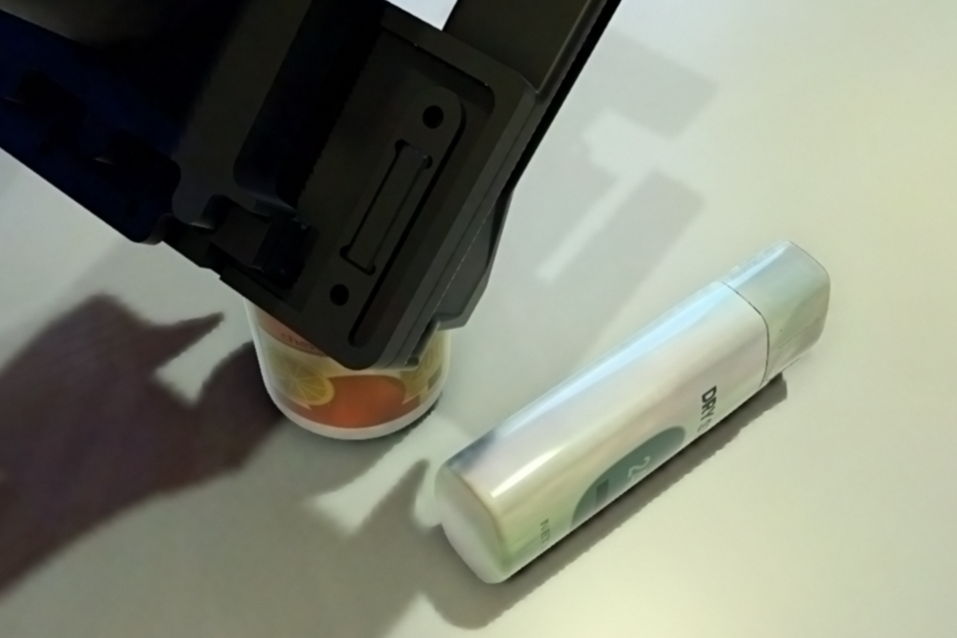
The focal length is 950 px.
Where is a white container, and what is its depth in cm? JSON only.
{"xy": [577, 444], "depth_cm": 22.5}
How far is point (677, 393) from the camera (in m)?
0.238
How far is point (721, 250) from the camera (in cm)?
32.0
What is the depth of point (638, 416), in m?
0.232
